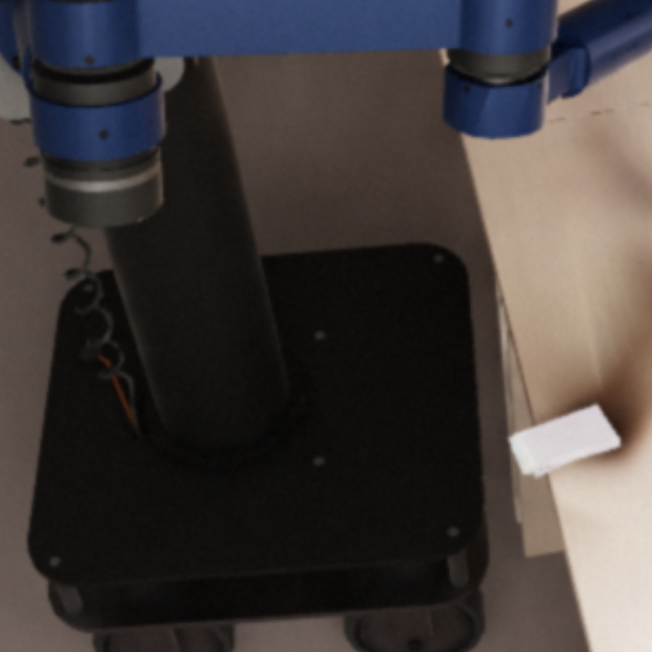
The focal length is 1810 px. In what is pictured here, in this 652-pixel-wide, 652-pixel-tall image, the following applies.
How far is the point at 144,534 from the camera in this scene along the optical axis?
81.36 inches

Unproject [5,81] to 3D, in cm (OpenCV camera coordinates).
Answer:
(-25.8, -19.7, 146.6)

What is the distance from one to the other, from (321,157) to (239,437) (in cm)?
99.9

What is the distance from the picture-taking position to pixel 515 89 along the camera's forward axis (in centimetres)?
125.5

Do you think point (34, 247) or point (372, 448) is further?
point (34, 247)

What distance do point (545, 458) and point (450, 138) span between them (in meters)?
1.474

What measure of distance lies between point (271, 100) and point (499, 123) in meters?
1.889

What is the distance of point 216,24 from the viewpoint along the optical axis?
1.224m

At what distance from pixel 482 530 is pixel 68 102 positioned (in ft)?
3.414

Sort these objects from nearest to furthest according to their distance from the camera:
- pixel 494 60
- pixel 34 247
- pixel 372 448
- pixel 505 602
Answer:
1. pixel 494 60
2. pixel 372 448
3. pixel 505 602
4. pixel 34 247

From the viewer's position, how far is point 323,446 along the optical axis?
6.949 ft

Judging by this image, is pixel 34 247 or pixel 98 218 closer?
pixel 98 218

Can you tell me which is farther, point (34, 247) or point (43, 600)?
point (34, 247)

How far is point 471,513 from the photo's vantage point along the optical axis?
2027 mm

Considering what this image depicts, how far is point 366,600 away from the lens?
2.083 metres

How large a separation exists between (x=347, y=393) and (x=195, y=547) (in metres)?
0.270

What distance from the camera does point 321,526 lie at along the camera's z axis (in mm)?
2042

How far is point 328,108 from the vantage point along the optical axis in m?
3.092

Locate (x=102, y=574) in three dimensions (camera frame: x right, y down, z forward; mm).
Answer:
(-251, 279, 2037)

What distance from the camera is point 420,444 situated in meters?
2.102

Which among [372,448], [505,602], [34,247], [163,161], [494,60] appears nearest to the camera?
[494,60]

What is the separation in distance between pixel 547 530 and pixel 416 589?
36.7 centimetres

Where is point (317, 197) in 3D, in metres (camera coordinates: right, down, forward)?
(-0.014, -0.210, 2.951)
